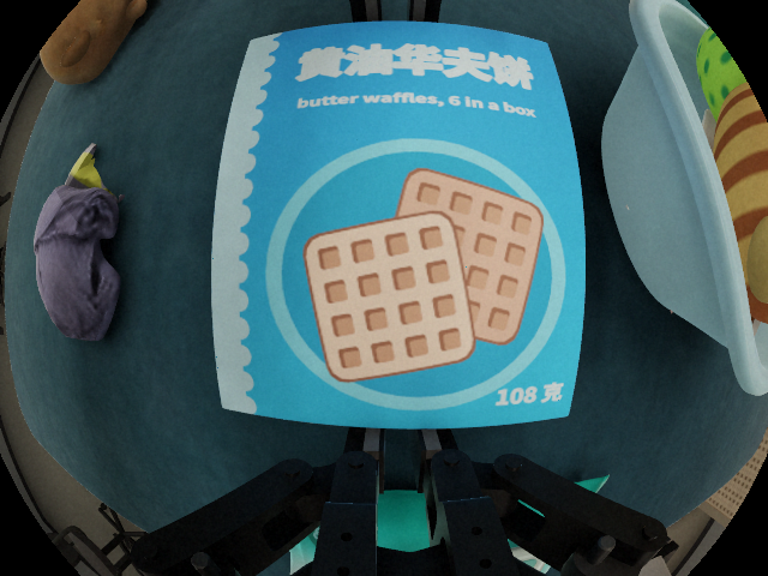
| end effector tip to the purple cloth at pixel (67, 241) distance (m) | 0.237 |
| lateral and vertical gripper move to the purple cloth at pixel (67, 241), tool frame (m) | left by 0.220, then up by 0.089 |
